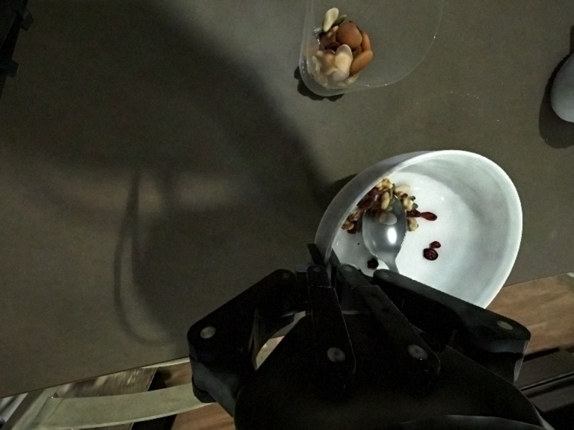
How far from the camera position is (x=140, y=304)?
0.23 meters

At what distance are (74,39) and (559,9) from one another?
437mm

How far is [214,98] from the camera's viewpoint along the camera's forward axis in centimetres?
18.4

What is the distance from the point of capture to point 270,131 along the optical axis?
0.20 metres

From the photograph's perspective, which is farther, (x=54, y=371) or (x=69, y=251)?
(x=54, y=371)

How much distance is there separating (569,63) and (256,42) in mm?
313

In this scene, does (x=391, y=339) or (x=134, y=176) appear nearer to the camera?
(x=391, y=339)

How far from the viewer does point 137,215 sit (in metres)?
0.20

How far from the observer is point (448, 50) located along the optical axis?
0.20m

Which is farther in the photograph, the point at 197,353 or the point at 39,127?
the point at 39,127

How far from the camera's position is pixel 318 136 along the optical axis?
0.21 metres

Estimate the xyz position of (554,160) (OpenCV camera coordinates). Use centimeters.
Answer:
(33.0, -6.7, 26.2)

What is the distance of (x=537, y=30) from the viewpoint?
0.21 meters

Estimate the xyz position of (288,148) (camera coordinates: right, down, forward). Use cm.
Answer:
(0.2, -6.5, 20.6)

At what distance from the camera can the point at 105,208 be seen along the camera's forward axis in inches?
7.64

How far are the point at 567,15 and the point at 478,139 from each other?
0.14 m

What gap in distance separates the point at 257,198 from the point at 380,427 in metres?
0.19
